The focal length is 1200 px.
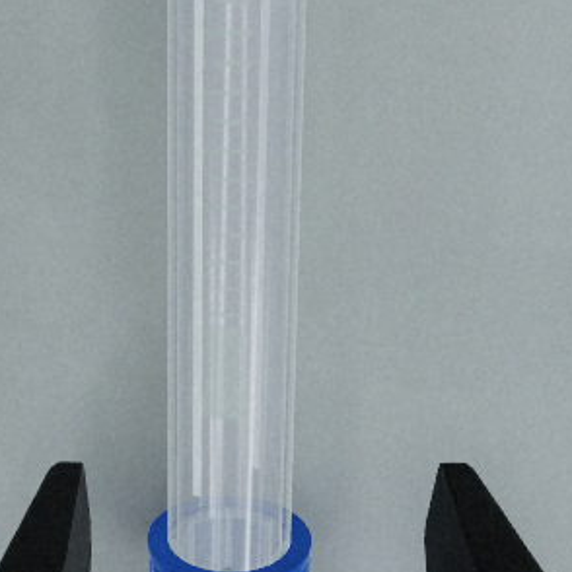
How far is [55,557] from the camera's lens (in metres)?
0.109

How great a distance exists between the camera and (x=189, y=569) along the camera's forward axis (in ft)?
0.489

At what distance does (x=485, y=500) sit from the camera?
120 millimetres

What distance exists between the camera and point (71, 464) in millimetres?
123
